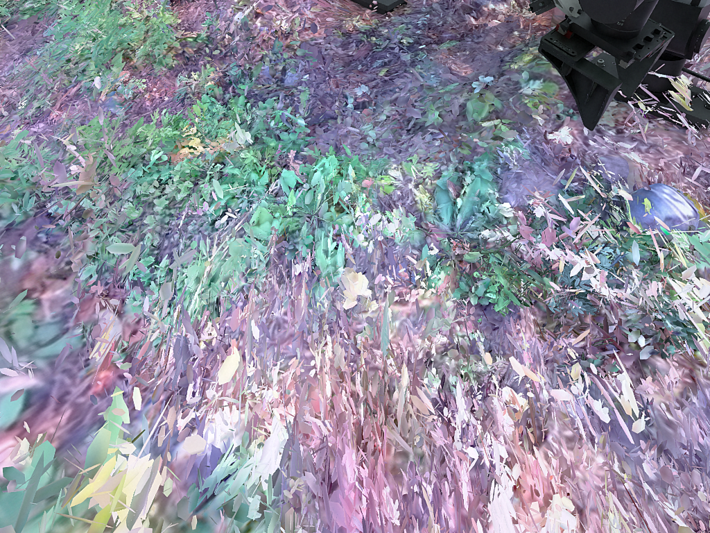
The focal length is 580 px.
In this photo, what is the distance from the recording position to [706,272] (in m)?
0.677

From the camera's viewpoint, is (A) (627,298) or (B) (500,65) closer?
(A) (627,298)

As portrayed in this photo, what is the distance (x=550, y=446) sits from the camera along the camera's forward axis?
1.835ft

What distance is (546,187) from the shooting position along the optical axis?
79.5cm

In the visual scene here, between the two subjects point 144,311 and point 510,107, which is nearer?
point 144,311

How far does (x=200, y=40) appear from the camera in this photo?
3.628 feet

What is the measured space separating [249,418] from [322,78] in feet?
2.184

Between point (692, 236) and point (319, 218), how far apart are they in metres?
0.461

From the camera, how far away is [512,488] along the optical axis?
0.517 m

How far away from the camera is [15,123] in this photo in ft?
3.063

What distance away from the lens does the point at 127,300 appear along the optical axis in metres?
0.720

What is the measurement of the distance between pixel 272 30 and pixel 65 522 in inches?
36.31

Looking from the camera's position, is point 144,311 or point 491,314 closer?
point 144,311

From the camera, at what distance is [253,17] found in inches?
42.83

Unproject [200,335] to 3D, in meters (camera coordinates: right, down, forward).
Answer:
(-0.177, 0.079, 0.660)

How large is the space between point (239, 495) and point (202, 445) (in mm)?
64

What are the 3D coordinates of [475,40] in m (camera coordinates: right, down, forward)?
(0.221, -0.414, 1.060)
